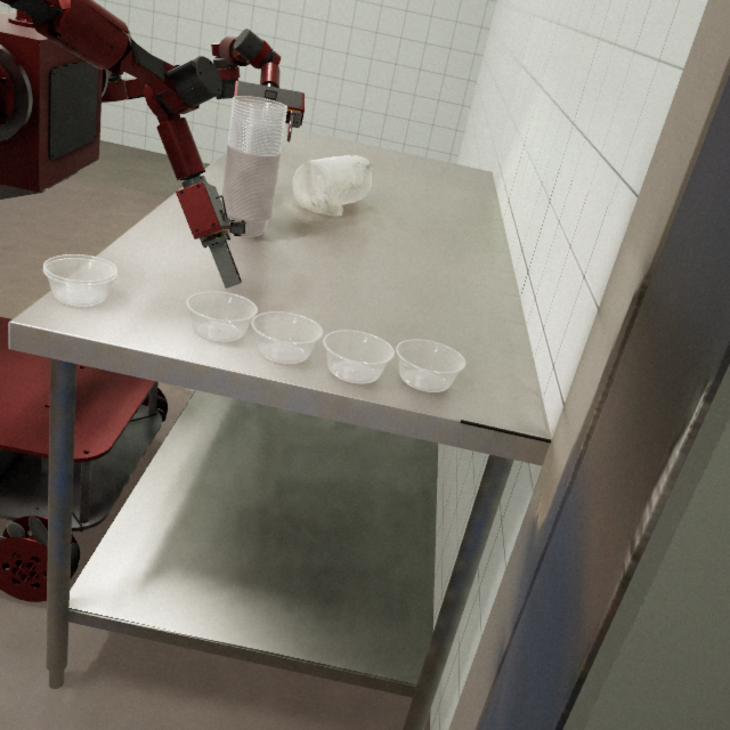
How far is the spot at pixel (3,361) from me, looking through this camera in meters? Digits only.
1.88
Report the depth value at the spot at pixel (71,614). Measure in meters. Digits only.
1.43
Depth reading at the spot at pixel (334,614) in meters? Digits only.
1.54
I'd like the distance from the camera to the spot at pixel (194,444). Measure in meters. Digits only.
1.96
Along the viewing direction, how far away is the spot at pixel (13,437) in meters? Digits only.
1.63
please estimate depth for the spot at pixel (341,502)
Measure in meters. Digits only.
1.87
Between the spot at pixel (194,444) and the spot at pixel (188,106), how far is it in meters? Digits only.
1.00
